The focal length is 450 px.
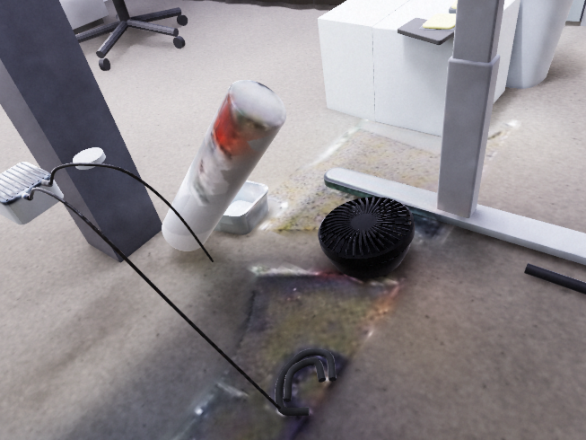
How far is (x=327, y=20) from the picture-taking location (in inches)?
51.86

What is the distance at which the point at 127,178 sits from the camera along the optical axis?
103.7 cm

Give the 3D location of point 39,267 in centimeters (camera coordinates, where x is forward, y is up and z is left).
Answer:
(113.3, -11.7, 63.3)

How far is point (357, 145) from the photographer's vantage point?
133.4cm

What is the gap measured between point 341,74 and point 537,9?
0.587m

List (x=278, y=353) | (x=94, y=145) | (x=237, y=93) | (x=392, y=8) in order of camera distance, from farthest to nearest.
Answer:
(x=392, y=8), (x=94, y=145), (x=278, y=353), (x=237, y=93)

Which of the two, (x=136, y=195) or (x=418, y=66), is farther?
(x=418, y=66)

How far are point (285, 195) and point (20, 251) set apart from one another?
71.2 centimetres

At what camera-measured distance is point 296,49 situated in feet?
6.498

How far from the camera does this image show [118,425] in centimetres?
78.5

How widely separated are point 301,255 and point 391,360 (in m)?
0.326

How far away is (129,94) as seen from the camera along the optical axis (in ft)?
6.134

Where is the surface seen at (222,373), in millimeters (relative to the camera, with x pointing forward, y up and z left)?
(829, -283, 130)

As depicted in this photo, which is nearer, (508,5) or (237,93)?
(237,93)

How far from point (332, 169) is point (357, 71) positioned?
35.7 centimetres

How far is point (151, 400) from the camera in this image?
81.0 centimetres

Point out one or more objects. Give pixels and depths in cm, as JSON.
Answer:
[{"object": "black round dome", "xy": [378, 230], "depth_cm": 91.4}, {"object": "dark grey slab", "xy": [428, 31], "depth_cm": 110.6}]

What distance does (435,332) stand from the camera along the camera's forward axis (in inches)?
32.37
